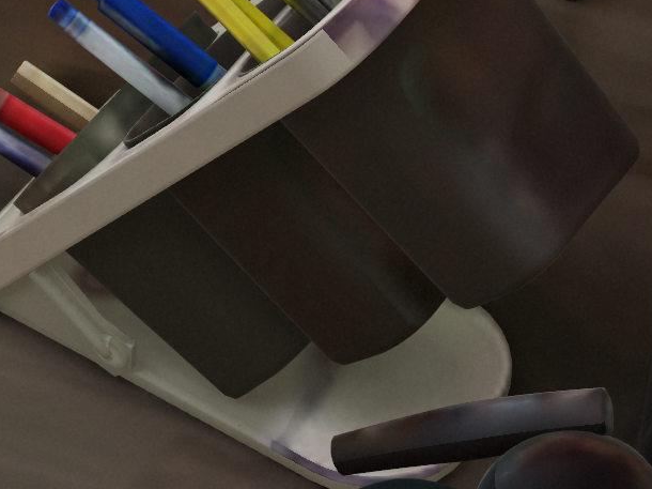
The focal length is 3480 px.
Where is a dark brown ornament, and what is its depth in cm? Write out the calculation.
Location: (541, 429)
Endpoints: (332, 438), (614, 438)
Size in the image = 614 - 332 = 282 px
Physical size ≈ 7.9 cm
Distance from the camera = focal length × physical size / size in the image = 3480 × 7.9 / 282 = 97.5 cm
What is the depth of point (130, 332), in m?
1.143
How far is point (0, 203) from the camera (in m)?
1.189
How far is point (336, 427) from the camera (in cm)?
111.7
